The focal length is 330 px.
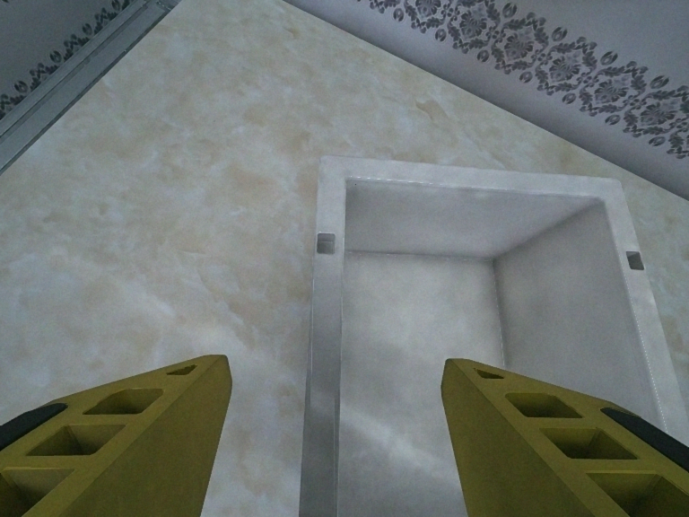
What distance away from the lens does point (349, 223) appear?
0.151 m

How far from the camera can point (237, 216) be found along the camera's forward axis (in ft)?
1.164

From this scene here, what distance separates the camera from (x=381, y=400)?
6.53 inches

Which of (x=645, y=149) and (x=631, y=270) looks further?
(x=645, y=149)

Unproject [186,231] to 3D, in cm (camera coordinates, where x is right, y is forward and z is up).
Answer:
(-16.6, 34.3, 2.9)

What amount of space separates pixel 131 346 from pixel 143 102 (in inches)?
10.97

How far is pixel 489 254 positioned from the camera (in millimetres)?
190

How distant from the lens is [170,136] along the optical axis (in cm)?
37.4

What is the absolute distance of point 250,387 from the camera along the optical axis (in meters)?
0.306

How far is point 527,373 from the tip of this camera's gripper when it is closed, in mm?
117

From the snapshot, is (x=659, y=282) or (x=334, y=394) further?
(x=659, y=282)

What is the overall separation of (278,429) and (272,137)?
0.314 m

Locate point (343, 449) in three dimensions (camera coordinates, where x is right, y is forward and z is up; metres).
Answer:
(-0.001, 0.157, -0.092)

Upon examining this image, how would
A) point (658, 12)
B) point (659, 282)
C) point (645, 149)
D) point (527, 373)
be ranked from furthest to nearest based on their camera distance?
point (645, 149), point (659, 282), point (658, 12), point (527, 373)

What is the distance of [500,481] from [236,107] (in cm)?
43.4

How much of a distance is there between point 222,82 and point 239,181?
14.1cm

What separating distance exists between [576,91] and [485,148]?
0.395ft

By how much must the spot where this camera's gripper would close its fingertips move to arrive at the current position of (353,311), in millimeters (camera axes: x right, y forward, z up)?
(7, 83, 4)

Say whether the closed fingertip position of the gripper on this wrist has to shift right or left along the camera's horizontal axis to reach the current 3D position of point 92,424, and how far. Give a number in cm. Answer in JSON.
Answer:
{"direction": "left", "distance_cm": 4.2}

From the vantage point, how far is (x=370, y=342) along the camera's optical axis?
17.4 cm

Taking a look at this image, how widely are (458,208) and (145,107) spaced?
40.4 centimetres

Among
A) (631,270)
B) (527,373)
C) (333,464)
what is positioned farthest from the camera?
(527,373)

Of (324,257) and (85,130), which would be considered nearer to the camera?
(324,257)

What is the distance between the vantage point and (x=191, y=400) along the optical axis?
0.071 metres

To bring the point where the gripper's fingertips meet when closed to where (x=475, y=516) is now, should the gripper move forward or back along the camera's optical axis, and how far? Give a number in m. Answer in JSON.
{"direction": "back", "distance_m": 0.023}

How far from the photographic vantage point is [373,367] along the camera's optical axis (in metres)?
0.170

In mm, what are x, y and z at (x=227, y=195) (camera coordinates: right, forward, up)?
(-129, 361, 70)
